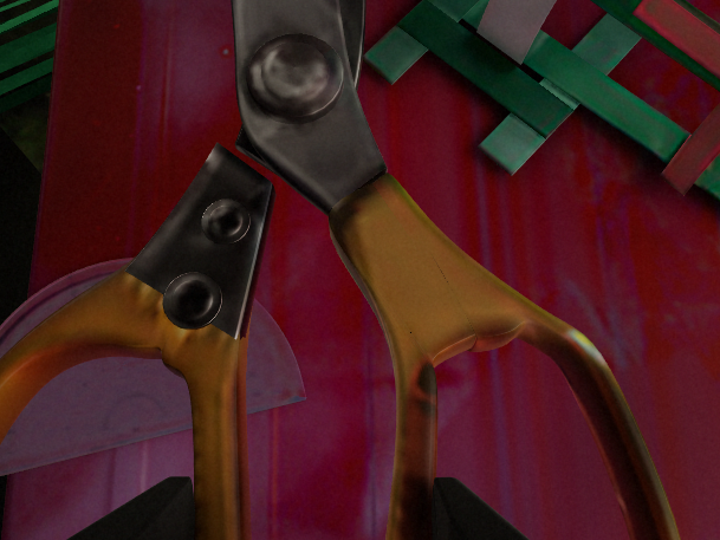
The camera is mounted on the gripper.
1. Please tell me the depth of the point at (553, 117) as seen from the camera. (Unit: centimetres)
The depth is 27.2 centimetres.
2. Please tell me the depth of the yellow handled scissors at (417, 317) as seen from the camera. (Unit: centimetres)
The depth is 10.8 centimetres.
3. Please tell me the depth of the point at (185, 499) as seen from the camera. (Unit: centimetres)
The depth is 9.5 centimetres.
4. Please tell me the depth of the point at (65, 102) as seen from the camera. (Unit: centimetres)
The depth is 28.0 centimetres.
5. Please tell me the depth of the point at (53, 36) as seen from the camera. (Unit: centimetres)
The depth is 83.4 centimetres.
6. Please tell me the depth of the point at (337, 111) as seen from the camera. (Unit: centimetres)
The depth is 12.0 centimetres.
